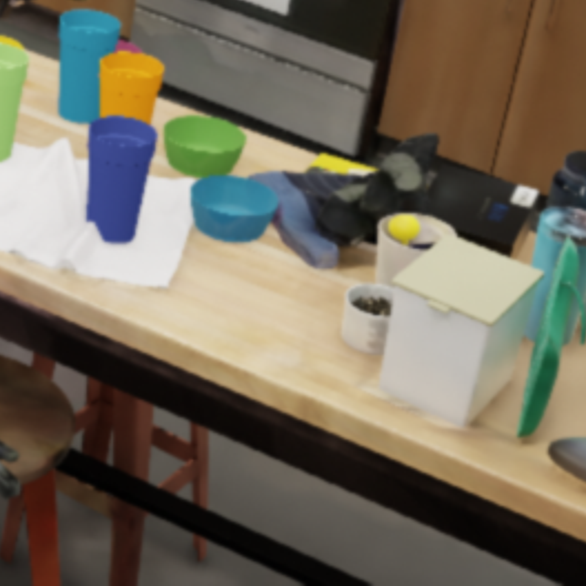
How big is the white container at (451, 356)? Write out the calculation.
Physical size ≈ 20.9 cm
Edges: (419, 408), (483, 248)
Size in pixels = √((483 - 419)² + (408 - 248)²) = 172 px
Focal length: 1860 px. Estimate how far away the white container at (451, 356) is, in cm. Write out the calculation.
Distance = focal length × physical size / size in pixels = 1860 × 20.9 / 172 = 226.0 cm
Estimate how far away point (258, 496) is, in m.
3.697
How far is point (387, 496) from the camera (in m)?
2.175
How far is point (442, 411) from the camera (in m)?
2.150
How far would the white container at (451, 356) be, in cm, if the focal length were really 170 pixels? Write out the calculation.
Distance = focal length × physical size / size in pixels = 170 × 20.9 / 172 = 20.7 cm
